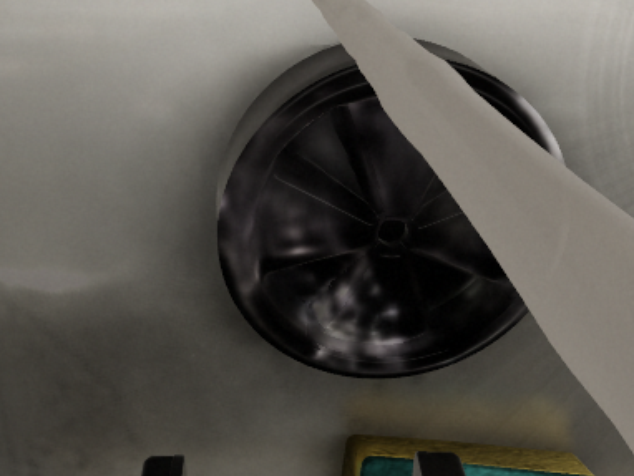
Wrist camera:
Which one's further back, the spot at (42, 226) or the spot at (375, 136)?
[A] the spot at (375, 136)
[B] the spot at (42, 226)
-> [B] the spot at (42, 226)
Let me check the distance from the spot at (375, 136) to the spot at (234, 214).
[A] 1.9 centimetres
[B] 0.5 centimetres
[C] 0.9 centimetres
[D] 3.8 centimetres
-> [D] 3.8 centimetres
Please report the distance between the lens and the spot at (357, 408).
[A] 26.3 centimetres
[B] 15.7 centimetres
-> [A] 26.3 centimetres
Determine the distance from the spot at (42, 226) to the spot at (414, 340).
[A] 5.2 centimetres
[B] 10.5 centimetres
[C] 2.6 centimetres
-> [B] 10.5 centimetres
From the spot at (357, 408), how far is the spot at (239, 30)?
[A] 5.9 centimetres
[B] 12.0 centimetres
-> [B] 12.0 centimetres
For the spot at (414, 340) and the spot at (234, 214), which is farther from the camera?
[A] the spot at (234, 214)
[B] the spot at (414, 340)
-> [B] the spot at (414, 340)
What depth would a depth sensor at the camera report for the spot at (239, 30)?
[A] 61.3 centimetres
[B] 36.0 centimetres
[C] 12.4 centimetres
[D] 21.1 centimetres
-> [D] 21.1 centimetres
